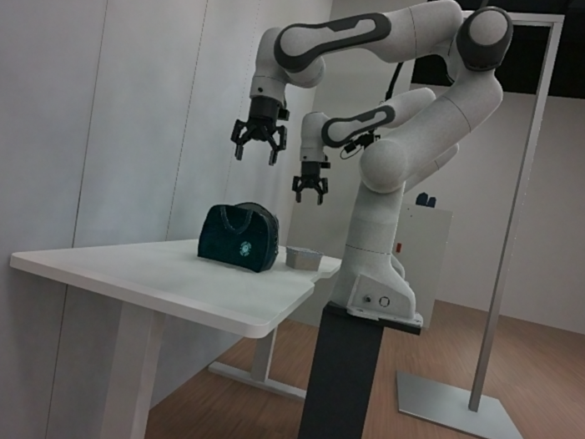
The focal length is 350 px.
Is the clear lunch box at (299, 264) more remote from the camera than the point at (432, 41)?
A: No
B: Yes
B
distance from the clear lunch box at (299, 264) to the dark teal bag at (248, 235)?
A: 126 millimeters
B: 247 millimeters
B
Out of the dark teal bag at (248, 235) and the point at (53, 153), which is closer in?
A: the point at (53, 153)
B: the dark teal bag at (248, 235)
A
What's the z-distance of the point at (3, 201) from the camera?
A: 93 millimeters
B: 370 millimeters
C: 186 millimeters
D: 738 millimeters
D
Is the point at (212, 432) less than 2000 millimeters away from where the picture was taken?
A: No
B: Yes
B
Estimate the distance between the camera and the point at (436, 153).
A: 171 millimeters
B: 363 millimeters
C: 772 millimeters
C
